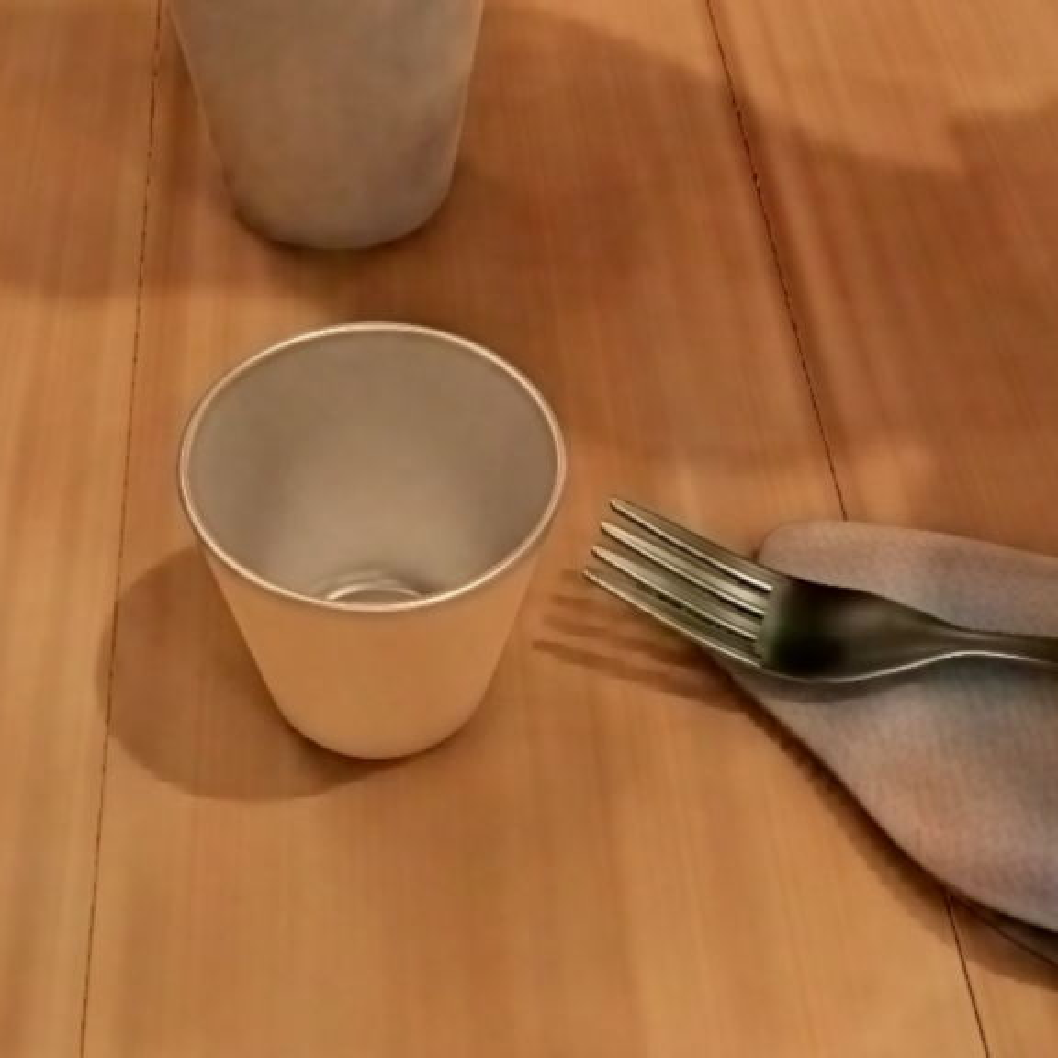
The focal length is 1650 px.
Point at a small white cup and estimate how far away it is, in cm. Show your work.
Location: (344, 445)
Opposite edges: (277, 705), (428, 326)
Size in the image = √((428 - 277)² + (705 - 326)²) = 408 px
Actual size ≈ 7.5 cm
Distance from the camera = focal length · actual size / size in the image = 1650 · 7.5 / 408 = 30.3 cm
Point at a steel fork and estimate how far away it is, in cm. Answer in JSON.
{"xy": [794, 632], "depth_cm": 32.2}
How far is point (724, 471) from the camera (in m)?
0.369
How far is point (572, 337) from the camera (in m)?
0.396
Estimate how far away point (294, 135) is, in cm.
37.6
